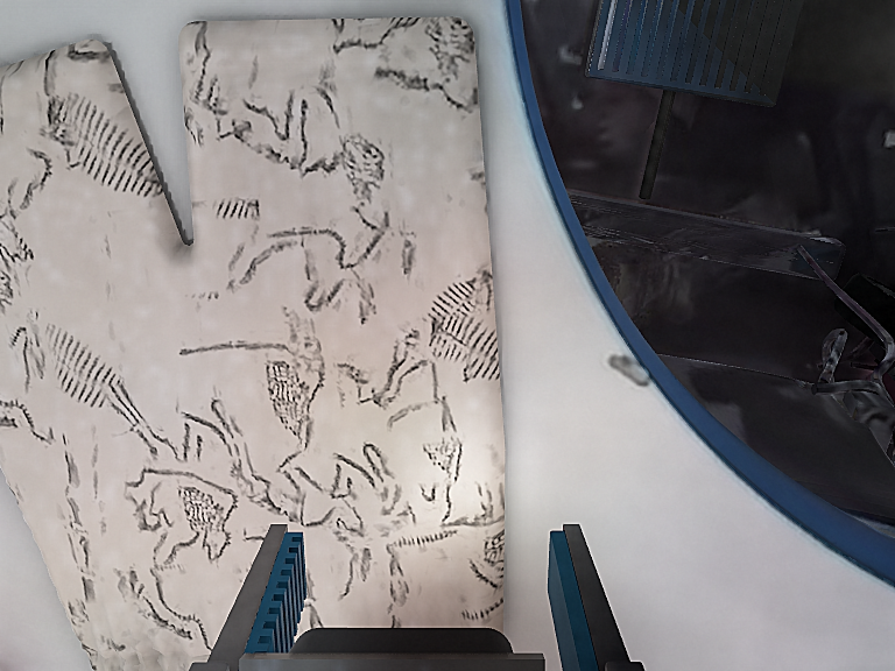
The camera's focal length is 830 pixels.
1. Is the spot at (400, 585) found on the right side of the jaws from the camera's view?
Nope
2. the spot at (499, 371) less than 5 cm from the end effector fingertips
Nope
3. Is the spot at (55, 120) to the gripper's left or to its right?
Left, no doubt.
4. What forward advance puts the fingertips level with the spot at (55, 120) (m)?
Estimated 0.100 m.
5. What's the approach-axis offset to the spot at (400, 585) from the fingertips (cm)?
8.2 cm along the approach axis.
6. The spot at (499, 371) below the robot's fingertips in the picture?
Nope.
